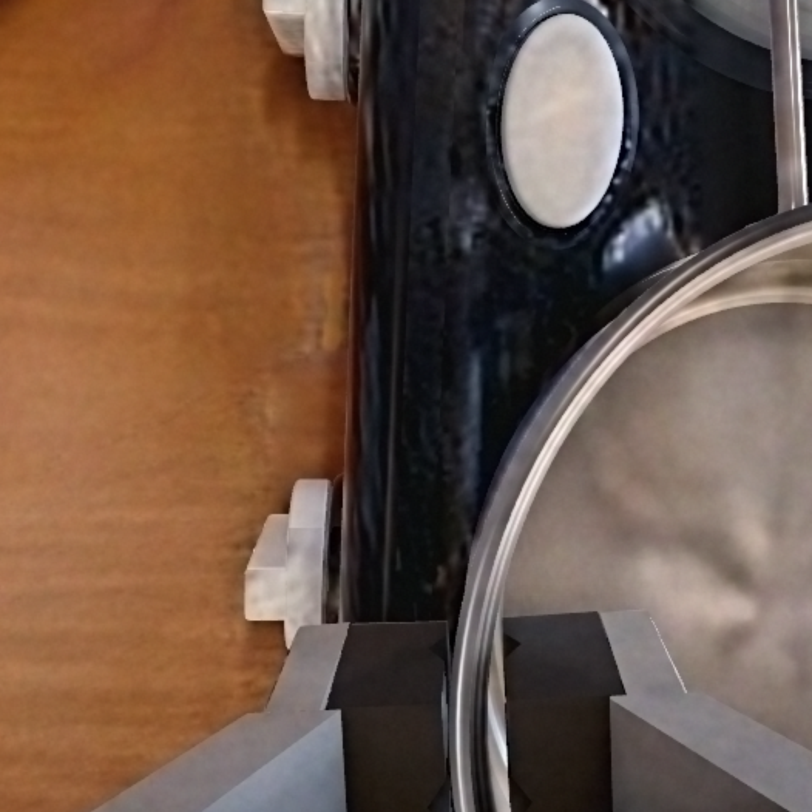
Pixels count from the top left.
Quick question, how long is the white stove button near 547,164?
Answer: approximately 2.9 cm
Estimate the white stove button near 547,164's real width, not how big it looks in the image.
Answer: approximately 1.7 cm
